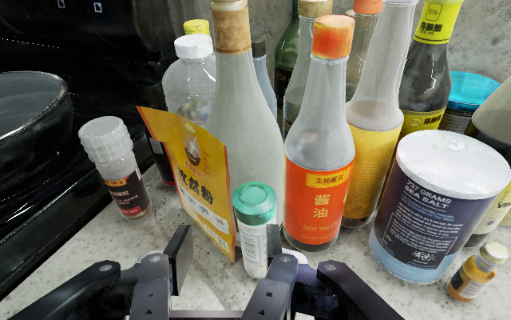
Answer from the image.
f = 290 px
In this wrist-cam shot, should you move up or down to point straight at the bottle near (322, 116)? Reply in plain English.
Should be up.
Would moving the gripper 5 centimetres in its pointing direction leave it still before the cylindrical container near (452, 174)? True or false?
true
Does the end effector have to travel left to line up with the cylindrical container near (452, 174)? True or false?
false
How much reach is still needed along the approach axis to get level with the bottle near (322, 116)? Reply in plain English.
The bottle near (322, 116) is 7.9 centimetres ahead.
